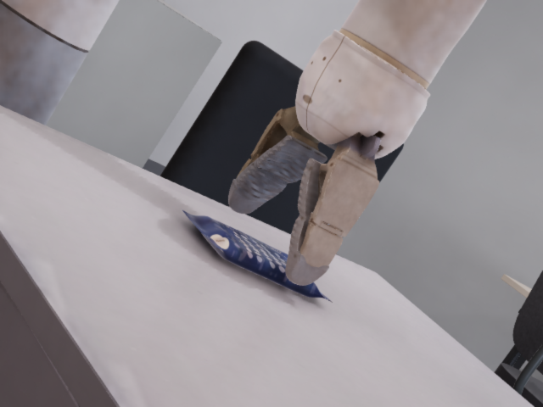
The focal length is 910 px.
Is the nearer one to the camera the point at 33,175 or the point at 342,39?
the point at 33,175

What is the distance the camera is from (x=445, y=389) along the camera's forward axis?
2.331 feet

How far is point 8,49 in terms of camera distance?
39.62 inches

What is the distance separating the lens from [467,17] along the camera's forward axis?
2.063 ft

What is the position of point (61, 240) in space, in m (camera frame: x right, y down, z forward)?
(-0.112, 0.020, 0.484)

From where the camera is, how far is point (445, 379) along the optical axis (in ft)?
2.435

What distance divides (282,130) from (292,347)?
22.0 cm

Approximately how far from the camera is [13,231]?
17.84 inches

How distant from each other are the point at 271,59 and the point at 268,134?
89.5 cm

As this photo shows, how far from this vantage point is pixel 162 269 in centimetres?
54.7

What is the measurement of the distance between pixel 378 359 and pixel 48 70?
559mm

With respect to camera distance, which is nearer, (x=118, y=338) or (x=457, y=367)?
(x=118, y=338)

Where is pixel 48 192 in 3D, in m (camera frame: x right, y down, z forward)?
(-0.135, -0.007, 0.551)

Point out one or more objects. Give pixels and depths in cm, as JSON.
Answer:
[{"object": "snack bar", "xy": [235, 240], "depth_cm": 67.4}]

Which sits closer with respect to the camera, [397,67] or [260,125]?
[397,67]

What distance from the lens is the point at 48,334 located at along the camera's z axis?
392 millimetres

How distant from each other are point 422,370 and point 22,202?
364 millimetres

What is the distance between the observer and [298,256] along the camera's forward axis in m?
0.643
